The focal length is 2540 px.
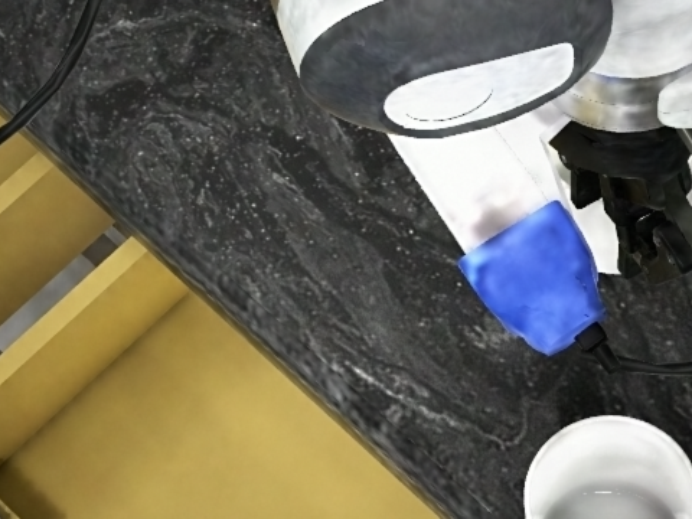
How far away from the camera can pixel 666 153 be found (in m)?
1.023

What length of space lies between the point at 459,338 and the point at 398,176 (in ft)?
0.318

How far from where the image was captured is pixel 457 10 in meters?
0.857

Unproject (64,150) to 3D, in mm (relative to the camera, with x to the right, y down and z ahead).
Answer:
(-149, -58, 1344)

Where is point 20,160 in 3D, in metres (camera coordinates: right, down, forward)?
(-0.194, -0.059, 1.513)

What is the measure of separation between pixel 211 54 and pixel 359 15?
50.4 centimetres

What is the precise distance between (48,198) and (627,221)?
45.0 centimetres

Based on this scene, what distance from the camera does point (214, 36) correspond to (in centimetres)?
136.0

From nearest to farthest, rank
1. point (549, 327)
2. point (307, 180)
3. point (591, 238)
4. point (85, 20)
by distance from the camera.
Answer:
point (85, 20), point (549, 327), point (591, 238), point (307, 180)

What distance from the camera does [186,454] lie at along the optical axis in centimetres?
142.4

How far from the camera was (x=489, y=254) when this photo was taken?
38.12 inches

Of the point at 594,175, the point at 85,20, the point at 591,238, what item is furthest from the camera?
the point at 591,238

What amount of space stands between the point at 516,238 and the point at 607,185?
0.394 ft

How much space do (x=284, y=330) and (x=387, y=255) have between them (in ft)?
0.215

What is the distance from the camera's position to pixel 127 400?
4.729 ft

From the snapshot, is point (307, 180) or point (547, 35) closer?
point (547, 35)

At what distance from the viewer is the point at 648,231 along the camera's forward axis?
43.72 inches

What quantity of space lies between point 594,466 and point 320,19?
400 mm

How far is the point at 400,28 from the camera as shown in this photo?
0.858 metres

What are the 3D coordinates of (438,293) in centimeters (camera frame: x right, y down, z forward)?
(4.7, 1.7, 128.6)

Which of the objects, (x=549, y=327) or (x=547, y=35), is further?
(x=549, y=327)

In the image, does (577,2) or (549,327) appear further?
(549,327)

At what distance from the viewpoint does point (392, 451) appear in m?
1.257
